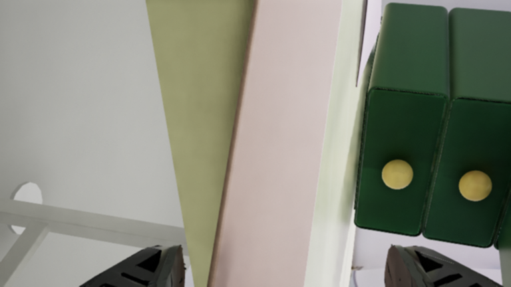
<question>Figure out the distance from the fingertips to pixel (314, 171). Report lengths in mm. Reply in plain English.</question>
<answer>That's about 75 mm.</answer>
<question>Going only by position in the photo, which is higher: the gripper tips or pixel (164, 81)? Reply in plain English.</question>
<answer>Pixel (164, 81) is higher in the photo.</answer>
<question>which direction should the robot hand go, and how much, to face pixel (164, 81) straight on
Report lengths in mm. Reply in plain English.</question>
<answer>Shift 21 mm left and 18 mm up.</answer>
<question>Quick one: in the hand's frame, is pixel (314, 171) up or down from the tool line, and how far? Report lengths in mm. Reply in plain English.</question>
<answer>It's 30 mm down.</answer>
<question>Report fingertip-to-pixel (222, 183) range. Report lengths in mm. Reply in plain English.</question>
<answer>Roughly 32 mm.</answer>
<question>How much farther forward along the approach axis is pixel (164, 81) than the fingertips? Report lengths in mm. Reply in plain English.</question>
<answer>Still 28 mm.</answer>
